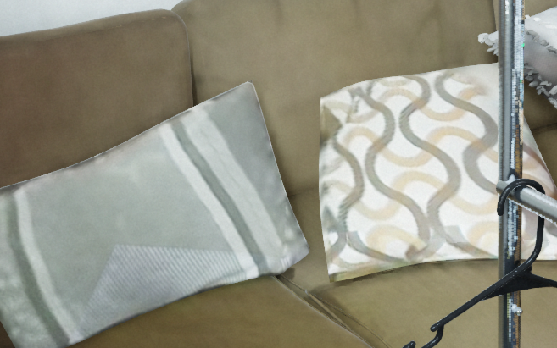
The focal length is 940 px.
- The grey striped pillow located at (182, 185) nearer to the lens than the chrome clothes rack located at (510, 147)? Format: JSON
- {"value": false}
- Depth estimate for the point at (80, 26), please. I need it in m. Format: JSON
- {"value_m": 1.76}
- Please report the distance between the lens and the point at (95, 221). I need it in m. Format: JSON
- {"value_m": 1.58}
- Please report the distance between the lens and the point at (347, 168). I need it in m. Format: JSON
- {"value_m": 1.67}
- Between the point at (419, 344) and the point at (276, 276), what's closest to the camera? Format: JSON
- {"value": "point at (419, 344)"}
